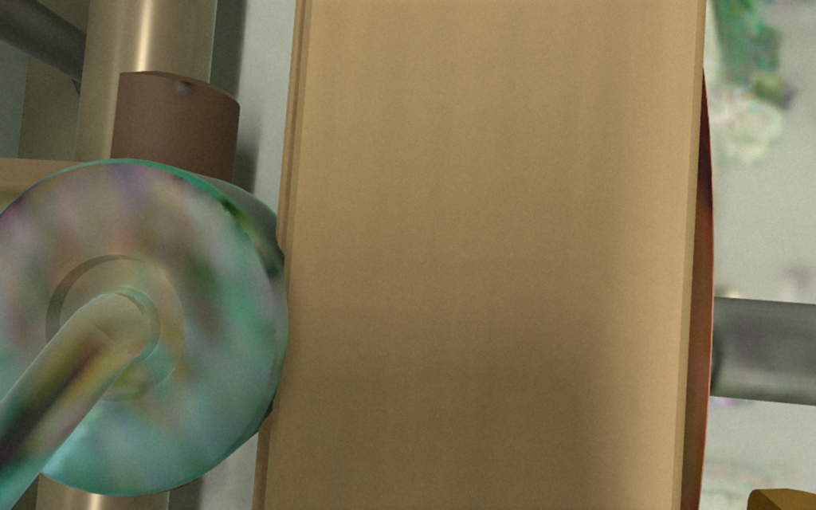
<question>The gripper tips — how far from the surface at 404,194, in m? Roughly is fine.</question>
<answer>0.05 m from the fingertips.</answer>
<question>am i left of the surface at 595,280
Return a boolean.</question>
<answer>true</answer>
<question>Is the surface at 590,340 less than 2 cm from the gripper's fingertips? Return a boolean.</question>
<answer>false</answer>
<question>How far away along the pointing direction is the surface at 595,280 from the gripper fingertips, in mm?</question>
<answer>Around 13 mm forward.</answer>
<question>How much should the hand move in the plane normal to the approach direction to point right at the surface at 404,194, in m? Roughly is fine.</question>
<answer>You'd move 0.01 m left and 0.04 m up.</answer>
